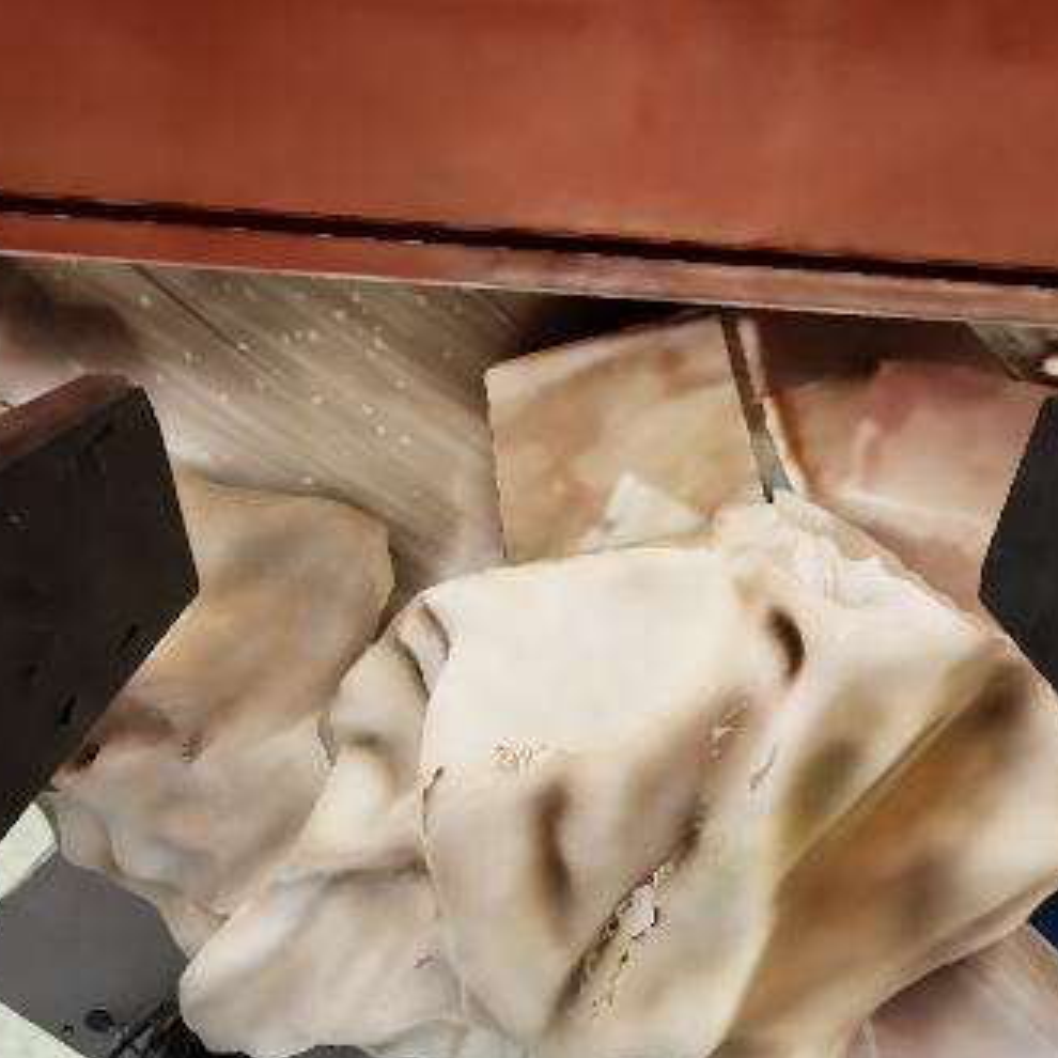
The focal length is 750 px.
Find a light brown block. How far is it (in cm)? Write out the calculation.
Pixel: (559, 440)
Opposite edges: (497, 469), (739, 408)
Span in pixels = sqrt((739 - 497)^2 + (469 - 408)^2) = 250 px
True span: about 6.1 cm
Depth = focal length * true span / span in pixels = 750 * 6.1 / 250 = 18.3 cm
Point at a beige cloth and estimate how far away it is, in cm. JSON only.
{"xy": [607, 844], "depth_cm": 11.9}
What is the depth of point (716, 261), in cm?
15.8
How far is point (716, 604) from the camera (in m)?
0.138
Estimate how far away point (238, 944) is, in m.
0.170
